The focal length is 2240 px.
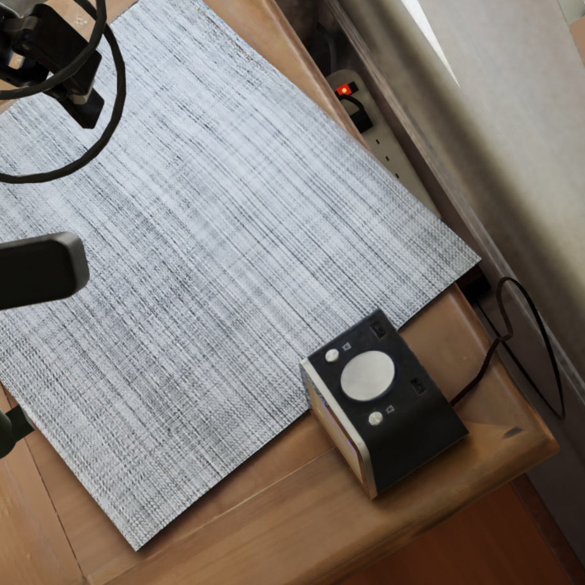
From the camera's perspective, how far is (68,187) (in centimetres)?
183.1

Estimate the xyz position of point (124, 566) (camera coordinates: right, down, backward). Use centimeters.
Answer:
(-12.1, 19.8, -161.8)

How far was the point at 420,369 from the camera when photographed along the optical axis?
153.9 cm

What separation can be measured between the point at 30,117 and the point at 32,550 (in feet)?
1.355

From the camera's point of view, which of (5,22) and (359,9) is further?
(359,9)

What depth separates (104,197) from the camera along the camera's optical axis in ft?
5.945

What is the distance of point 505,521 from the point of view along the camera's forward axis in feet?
5.533

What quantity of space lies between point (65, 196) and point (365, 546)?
439mm

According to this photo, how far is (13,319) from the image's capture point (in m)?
1.776

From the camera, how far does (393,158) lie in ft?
8.278

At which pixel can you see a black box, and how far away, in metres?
(387,425), 1.524 metres

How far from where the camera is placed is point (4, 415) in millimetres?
1157

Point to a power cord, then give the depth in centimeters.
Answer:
(472, 282), 239.3 centimeters

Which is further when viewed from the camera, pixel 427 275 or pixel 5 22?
pixel 427 275

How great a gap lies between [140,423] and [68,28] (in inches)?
17.86

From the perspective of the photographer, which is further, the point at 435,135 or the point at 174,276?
the point at 435,135

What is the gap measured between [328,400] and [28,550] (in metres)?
0.269

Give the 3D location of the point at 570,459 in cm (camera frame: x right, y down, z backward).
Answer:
(28.2, 16.9, -227.2)

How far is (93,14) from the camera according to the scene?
1219mm
